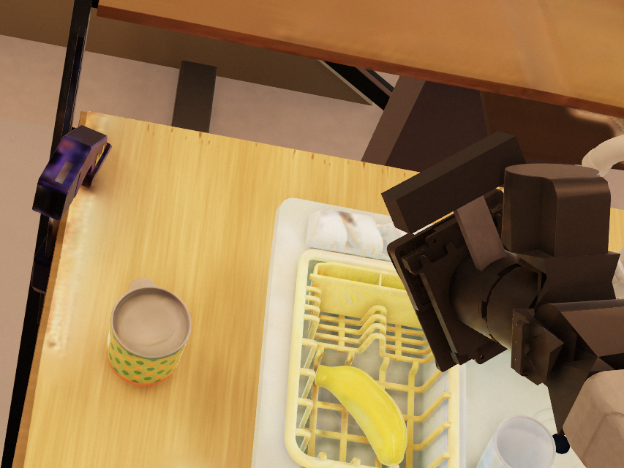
| true distance the can seen at <134, 345> to the yellow dish rack seen at <350, 275> | 182 mm |
| viewer distance to the yellow toy banana seen at <363, 391> | 1056 mm |
| depth of the yellow dish rack seen at <350, 275> | 1090 mm |
| the can seen at <134, 345> z distance from camera | 1052 mm |
